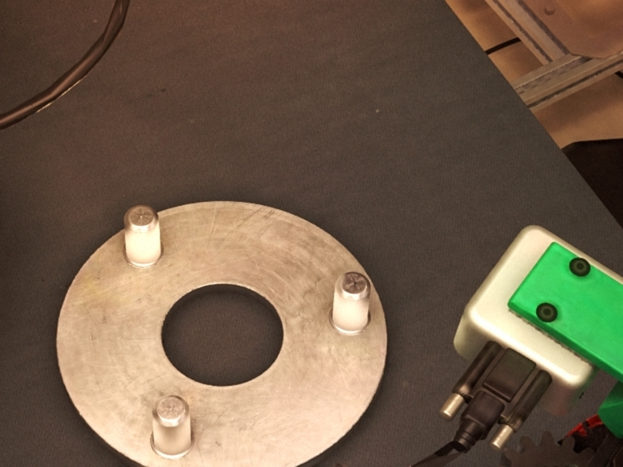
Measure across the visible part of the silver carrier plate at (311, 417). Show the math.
Actual size ≈ 13.7 cm
Edge pixels: (56, 334), (386, 334)
Size in pixels = 386 - 56 = 330 px
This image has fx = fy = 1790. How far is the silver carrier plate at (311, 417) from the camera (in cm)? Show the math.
Depth = focal length * actual size / size in pixels = 1790 * 13.7 / 330 = 74.3 cm
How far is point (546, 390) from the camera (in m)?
0.527
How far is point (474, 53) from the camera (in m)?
0.851
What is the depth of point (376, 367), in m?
0.739
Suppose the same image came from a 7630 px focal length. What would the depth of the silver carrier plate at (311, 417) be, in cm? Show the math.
Depth = focal length * actual size / size in pixels = 7630 * 13.7 / 330 = 316.8 cm
